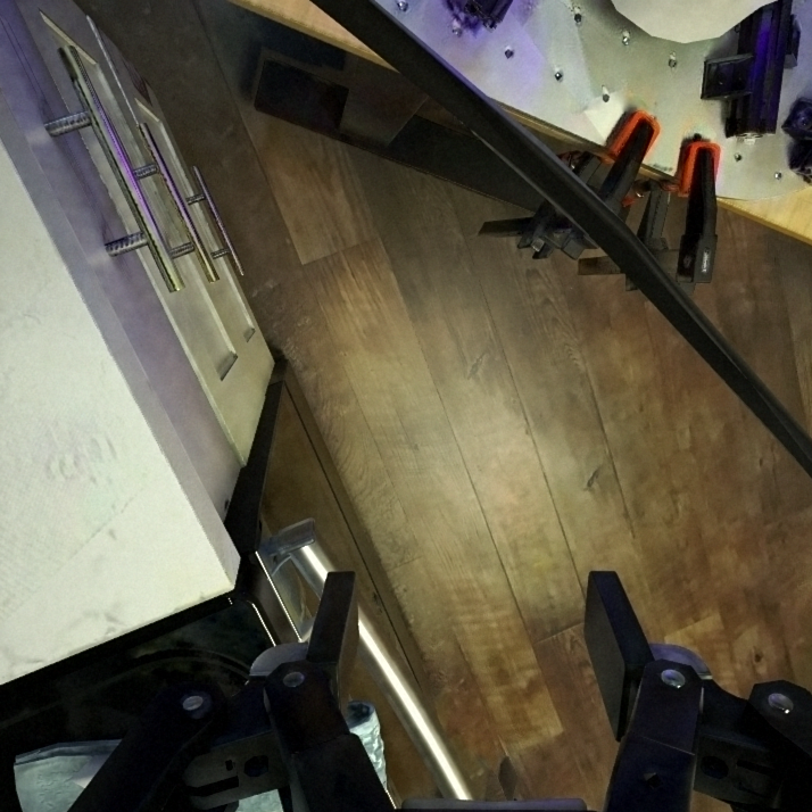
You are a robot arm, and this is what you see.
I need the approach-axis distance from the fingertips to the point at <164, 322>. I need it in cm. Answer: 34.4
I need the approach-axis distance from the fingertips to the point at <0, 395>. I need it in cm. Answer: 14.5
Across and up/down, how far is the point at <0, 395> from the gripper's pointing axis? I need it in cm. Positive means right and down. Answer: (-21.7, -1.3)
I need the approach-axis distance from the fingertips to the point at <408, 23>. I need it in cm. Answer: 36.2
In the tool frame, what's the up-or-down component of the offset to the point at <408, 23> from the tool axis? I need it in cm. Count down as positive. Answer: -21.2
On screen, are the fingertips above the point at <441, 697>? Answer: yes
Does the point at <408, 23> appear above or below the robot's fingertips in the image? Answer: above
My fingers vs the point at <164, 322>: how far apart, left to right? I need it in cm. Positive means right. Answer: -21.7
